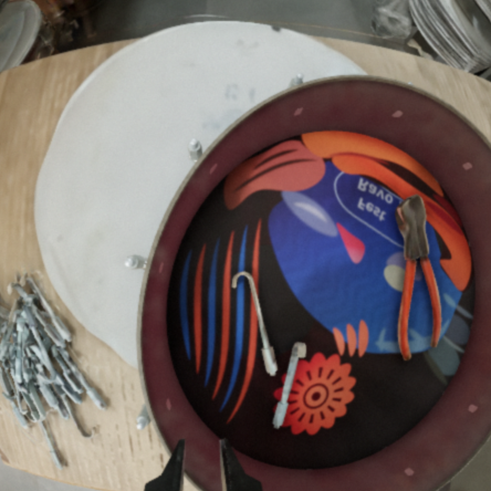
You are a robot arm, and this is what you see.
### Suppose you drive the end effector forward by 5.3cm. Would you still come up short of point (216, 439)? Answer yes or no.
yes

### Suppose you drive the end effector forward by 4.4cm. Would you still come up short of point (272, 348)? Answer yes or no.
yes

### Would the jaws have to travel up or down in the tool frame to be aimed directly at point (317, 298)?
up

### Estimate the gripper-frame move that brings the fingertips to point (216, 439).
right by 1.1cm, down by 7.6cm and forward by 7.9cm

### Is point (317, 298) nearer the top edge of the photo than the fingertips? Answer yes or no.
yes

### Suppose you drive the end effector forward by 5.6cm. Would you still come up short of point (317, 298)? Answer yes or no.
yes

